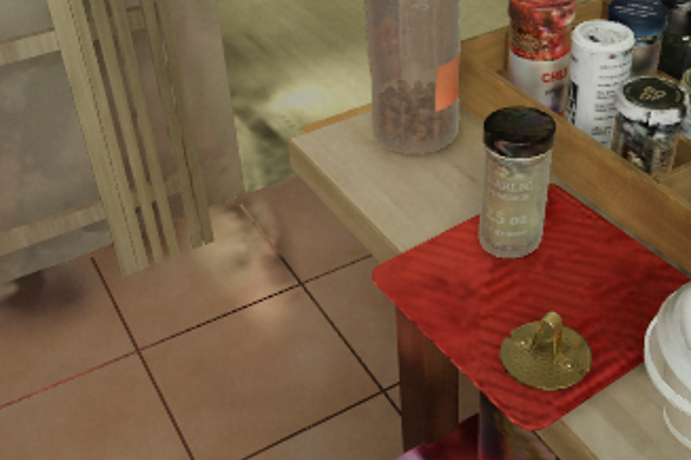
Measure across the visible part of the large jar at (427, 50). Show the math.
Physical size: about 7.6 cm
Edges: (367, 54), (460, 49)
Size in the image = sqrt((460 - 367)^2 + (54 - 49)^2) = 93 px
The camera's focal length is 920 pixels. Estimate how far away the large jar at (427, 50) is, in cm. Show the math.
Depth = focal length * physical size / size in the image = 920 * 7.6 / 93 = 75.2 cm
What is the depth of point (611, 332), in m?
0.611
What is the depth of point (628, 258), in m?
0.672
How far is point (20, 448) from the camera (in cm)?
162.9
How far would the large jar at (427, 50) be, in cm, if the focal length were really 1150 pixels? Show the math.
Depth = focal length * physical size / size in the image = 1150 * 7.6 / 93 = 94.0 cm
